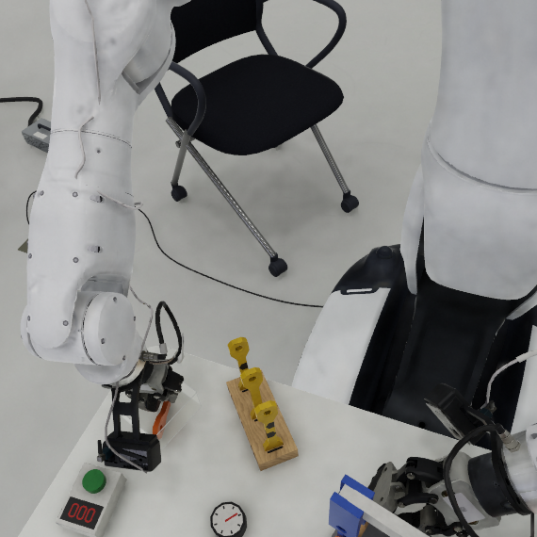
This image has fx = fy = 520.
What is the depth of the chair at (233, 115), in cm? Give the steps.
Physical span ≈ 56.4 cm
Edges: (166, 120), (336, 109)
Apparent span = √((336 − 166)² + (120 − 109)²) = 170 px
Depth = focal length × physical span / apparent span = 520 × 56.4 / 170 = 172.5 cm
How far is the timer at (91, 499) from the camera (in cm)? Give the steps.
Physical span ≈ 6.5 cm
Edges: (69, 490), (114, 509)
Apparent span = √((114 − 69)² + (509 − 490)²) = 49 px
Depth = focal length × physical span / apparent span = 520 × 6.5 / 49 = 69.0 cm
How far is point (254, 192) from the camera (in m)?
2.115
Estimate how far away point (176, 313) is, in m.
1.780
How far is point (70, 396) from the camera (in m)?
1.631
